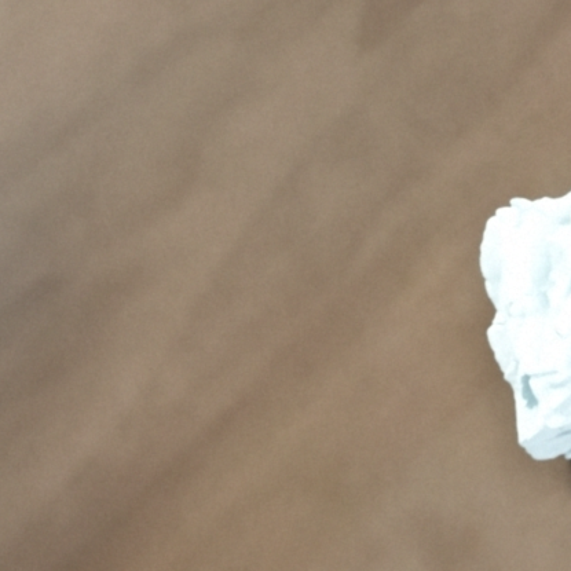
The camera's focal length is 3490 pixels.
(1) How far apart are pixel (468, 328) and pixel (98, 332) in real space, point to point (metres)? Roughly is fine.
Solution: around 0.09 m
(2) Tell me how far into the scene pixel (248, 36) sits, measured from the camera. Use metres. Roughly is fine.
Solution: around 0.82 m
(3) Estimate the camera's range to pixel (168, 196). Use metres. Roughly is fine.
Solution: around 0.82 m
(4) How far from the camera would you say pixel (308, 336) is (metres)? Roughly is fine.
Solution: around 0.81 m
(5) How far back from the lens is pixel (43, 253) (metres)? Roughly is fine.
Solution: around 0.82 m
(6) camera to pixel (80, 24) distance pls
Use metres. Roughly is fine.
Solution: around 0.83 m
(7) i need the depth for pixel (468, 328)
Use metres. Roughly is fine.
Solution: around 0.81 m
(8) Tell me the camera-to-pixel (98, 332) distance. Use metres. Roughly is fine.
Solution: around 0.81 m
